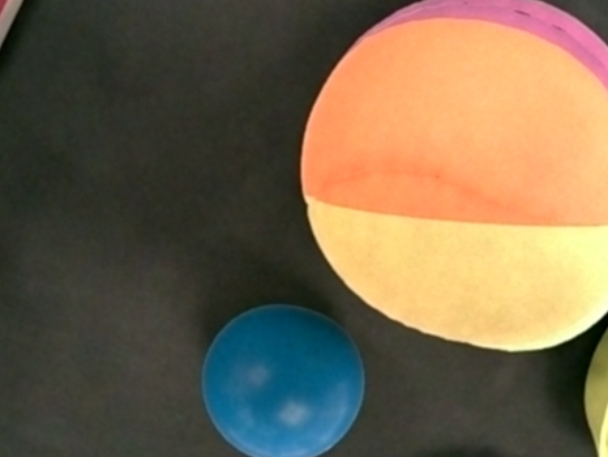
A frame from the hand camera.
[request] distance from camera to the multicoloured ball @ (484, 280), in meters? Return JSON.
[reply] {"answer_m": 0.116}
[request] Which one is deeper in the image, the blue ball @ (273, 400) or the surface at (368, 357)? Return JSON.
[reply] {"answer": "surface at (368, 357)"}
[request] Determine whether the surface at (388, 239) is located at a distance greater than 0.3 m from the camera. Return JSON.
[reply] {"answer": false}
